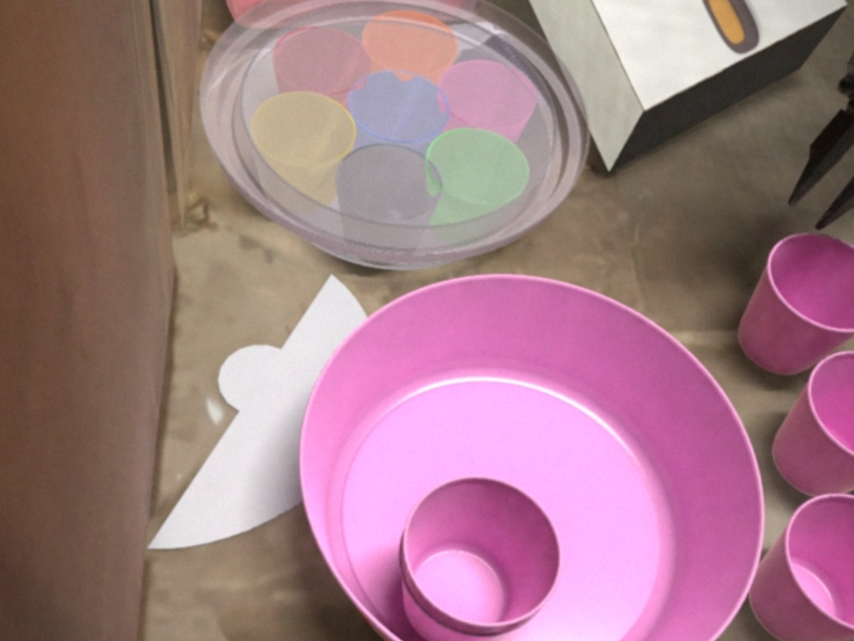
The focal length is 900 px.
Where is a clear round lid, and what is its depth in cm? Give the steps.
Location: (361, 185)
Edges: (198, 87), (588, 152)
Apparent span = √((588 - 198)² + (152 - 87)²) = 395 px
Physical span ≈ 26.6 cm
Depth = focal length · physical span / apparent span = 900 · 26.6 / 395 = 60.6 cm
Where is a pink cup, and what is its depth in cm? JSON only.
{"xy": [848, 563], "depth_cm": 53.2}
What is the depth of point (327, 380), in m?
0.502
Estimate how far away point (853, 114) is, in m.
0.543
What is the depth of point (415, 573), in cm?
50.4
